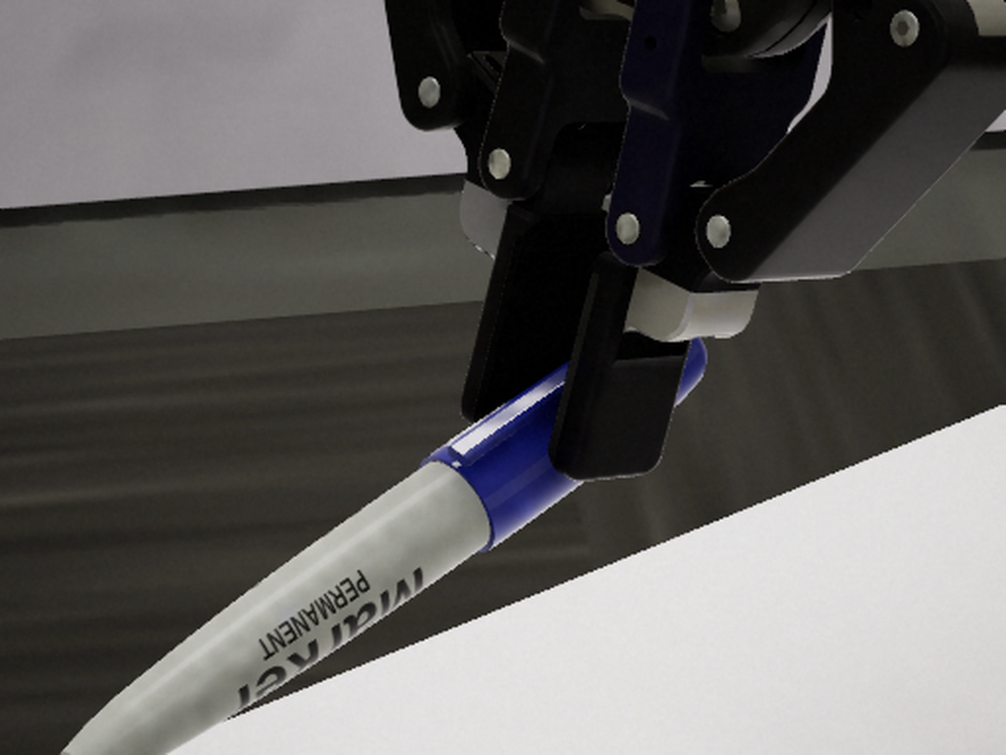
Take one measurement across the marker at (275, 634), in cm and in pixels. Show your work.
Real size ≈ 1.5 cm
Endpoints: (246, 592), (302, 671)
Size in pixels = √((302 - 246)² + (671 - 592)²) = 97 px
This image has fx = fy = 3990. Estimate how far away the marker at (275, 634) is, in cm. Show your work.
Distance = focal length · real size / size in pixels = 3990 · 1.5 / 97 = 61.7 cm
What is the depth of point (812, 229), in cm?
60.7
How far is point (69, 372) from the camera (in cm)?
216.6
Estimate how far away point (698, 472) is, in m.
2.067
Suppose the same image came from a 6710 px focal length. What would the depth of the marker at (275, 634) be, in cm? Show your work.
Distance = focal length · real size / size in pixels = 6710 · 1.5 / 97 = 103.8 cm
